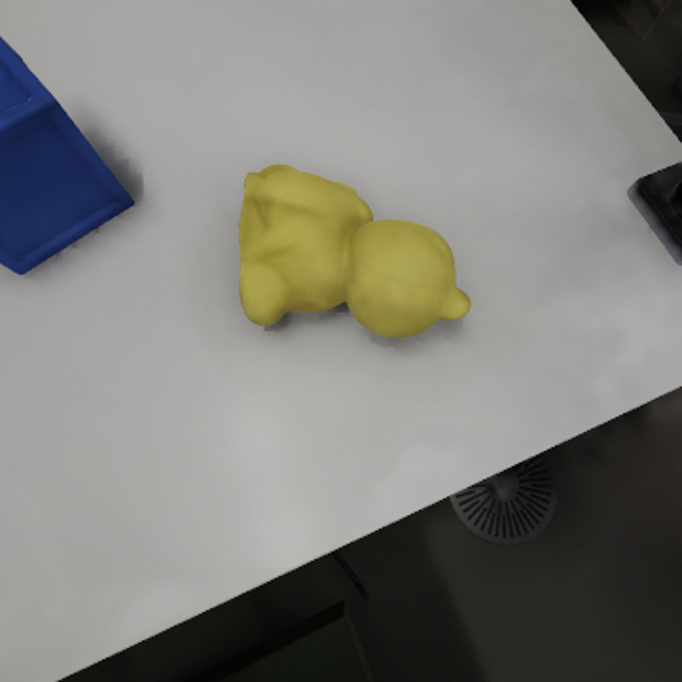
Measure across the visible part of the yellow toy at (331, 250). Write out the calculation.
True span ≈ 7.7 cm
Edges: (238, 242), (454, 261)
Apparent span = √((454 − 238)² + (261 − 242)²) = 217 px
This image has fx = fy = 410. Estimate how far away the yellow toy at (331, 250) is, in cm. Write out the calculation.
Distance = focal length × true span ÷ apparent span = 410 × 7.7 ÷ 217 = 14.5 cm
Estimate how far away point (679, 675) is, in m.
0.78
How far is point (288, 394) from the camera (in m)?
0.16
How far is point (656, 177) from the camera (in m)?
0.19
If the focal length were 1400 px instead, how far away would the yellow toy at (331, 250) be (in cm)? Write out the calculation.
Distance = focal length × true span ÷ apparent span = 1400 × 7.7 ÷ 217 = 49.7 cm
